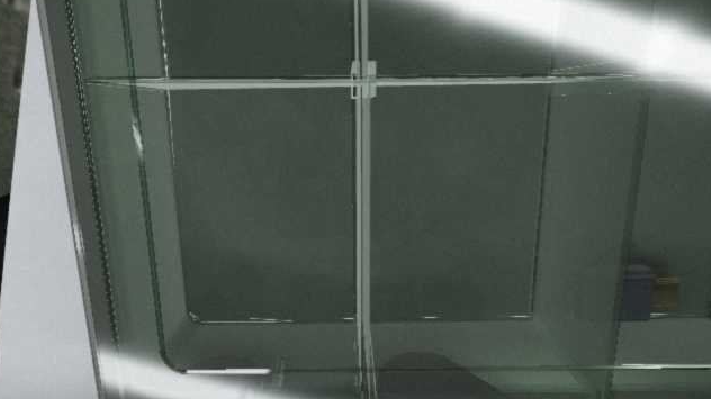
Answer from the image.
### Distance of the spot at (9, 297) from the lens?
About 13.6 centimetres

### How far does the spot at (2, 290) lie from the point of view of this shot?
About 13.6 centimetres

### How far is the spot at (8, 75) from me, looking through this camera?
About 79.0 centimetres

